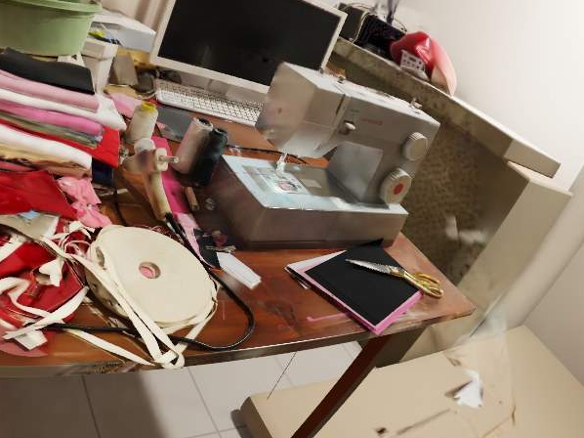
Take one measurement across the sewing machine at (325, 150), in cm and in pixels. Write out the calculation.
Physical size ≈ 31.0 cm
Edge pixels: (290, 249), (350, 82)
Size in the image = √((350 − 290)² + (249 − 82)²) = 177 px
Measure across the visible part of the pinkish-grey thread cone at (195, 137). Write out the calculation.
Physical size ≈ 11.8 cm
Edge pixels: (178, 172), (205, 118)
Size in the image = √((205 − 178)² + (172 − 118)²) = 60 px
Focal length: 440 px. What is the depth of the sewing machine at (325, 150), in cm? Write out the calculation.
Depth = focal length × physical size ÷ size in the image = 440 × 31.0 ÷ 177 = 77.1 cm
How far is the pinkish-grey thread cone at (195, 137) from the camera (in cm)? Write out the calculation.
Depth = focal length × physical size ÷ size in the image = 440 × 11.8 ÷ 60 = 86.5 cm
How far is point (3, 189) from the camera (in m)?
0.51
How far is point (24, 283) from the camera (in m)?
0.43
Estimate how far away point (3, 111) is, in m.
0.55
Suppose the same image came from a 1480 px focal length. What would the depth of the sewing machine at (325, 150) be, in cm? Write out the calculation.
Depth = focal length × physical size ÷ size in the image = 1480 × 31.0 ÷ 177 = 259.2 cm
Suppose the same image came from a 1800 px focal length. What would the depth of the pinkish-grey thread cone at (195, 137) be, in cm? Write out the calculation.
Depth = focal length × physical size ÷ size in the image = 1800 × 11.8 ÷ 60 = 354.0 cm
